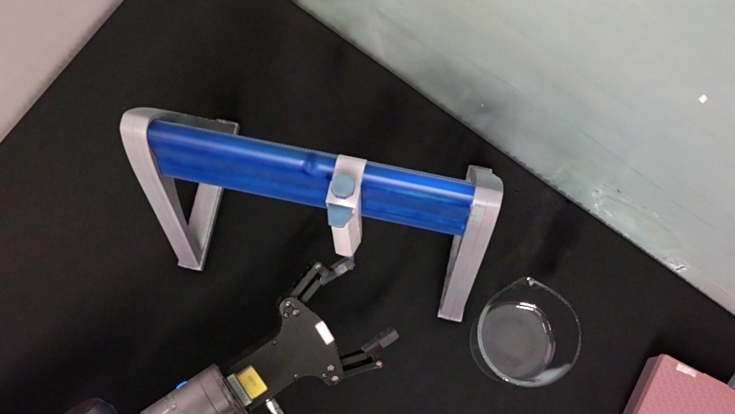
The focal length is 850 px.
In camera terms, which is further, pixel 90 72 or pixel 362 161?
pixel 90 72

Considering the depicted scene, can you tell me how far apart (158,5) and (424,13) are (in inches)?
14.48

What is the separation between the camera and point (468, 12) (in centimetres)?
69.1

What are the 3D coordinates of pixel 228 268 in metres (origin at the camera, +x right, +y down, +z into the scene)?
(-0.149, 0.066, 0.908)

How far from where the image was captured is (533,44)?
66.1 centimetres

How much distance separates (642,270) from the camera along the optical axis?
89.6cm

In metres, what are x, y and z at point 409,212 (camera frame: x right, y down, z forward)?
(0.034, 0.004, 0.681)

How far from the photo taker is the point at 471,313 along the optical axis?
89.2cm

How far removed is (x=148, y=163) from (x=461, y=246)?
0.865 ft

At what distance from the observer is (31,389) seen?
887 millimetres

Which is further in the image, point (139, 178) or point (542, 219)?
point (542, 219)

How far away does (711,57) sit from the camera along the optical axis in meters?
0.511

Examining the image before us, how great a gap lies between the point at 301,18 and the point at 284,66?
61 millimetres

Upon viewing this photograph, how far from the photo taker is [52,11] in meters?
1.428

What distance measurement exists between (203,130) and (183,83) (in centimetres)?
30.9

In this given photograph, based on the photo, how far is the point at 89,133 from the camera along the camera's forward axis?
94.3 cm

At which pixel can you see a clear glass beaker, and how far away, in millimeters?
(507,346), 862 millimeters

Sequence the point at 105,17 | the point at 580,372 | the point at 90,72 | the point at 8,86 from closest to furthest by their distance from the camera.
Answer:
1. the point at 580,372
2. the point at 90,72
3. the point at 8,86
4. the point at 105,17
